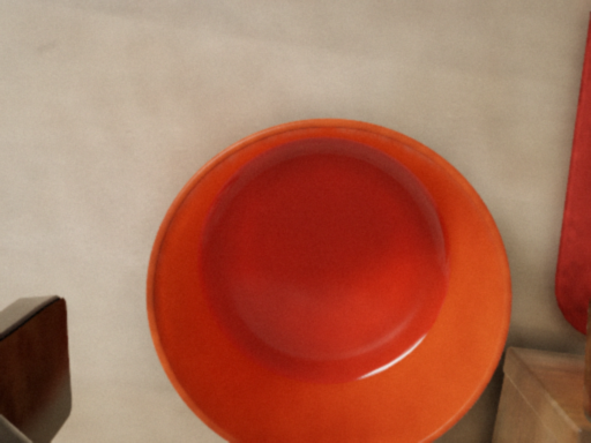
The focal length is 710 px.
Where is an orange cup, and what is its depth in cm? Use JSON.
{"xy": [336, 262], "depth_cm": 18.1}
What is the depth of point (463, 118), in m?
0.187
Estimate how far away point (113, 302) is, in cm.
19.5
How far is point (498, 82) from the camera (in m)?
0.186
